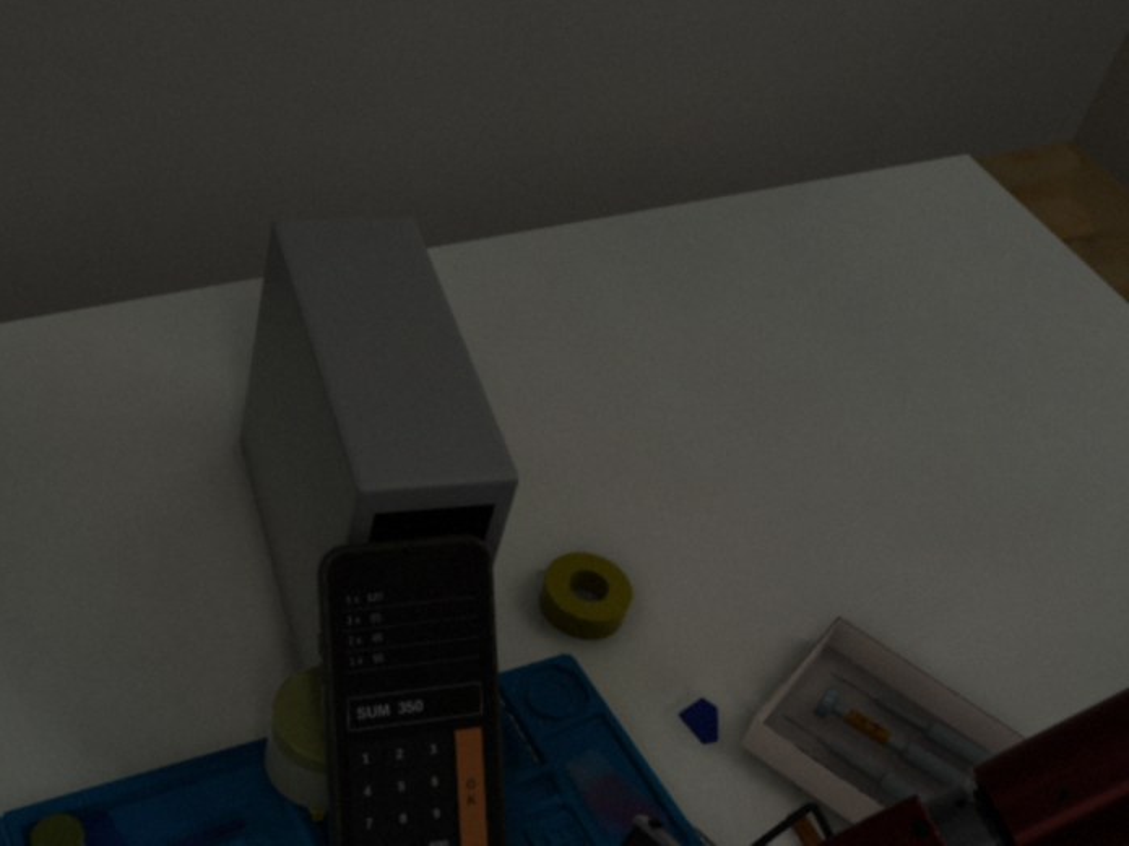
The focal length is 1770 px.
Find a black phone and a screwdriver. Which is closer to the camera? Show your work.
Black phone: pixel (413, 611), depth ≈ 78.1 cm
Screwdriver: pixel (936, 767), depth ≈ 89.8 cm
Depths: 78.1 < 89.8
Answer: black phone
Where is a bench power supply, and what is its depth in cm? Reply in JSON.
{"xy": [340, 423], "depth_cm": 78.8}
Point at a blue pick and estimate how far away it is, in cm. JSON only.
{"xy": [707, 733], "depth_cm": 89.9}
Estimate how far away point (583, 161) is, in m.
2.400
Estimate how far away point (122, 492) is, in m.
0.940
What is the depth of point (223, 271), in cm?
221.1
